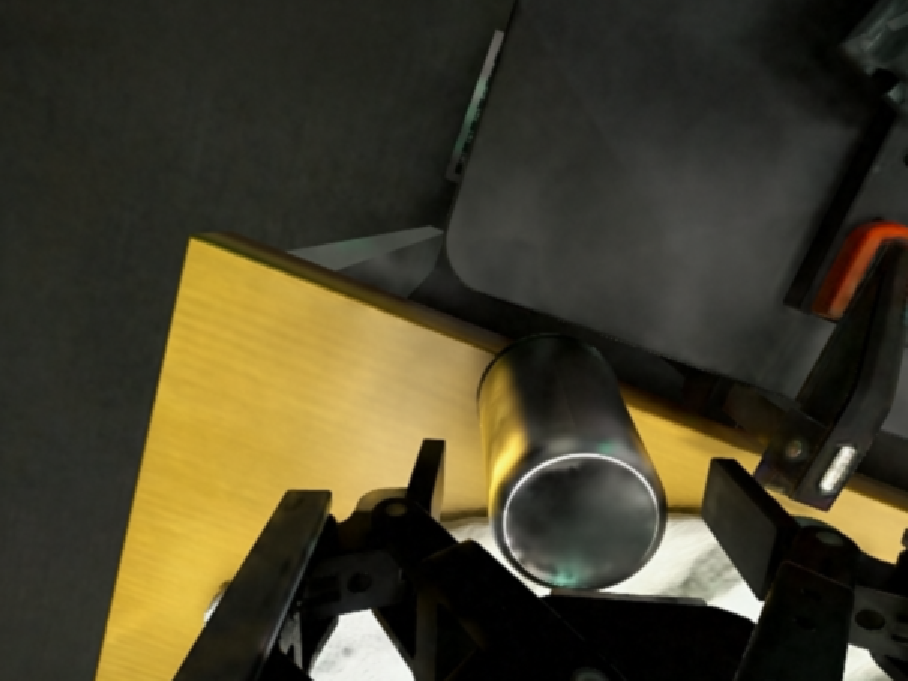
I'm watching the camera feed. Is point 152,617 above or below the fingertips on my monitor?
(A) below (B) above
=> A
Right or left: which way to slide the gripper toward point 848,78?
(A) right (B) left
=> A
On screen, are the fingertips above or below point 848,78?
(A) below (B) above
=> A
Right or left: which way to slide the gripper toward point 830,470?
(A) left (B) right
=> B
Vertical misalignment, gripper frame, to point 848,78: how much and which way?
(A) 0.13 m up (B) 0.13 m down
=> A
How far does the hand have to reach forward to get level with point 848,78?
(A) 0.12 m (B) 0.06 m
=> B
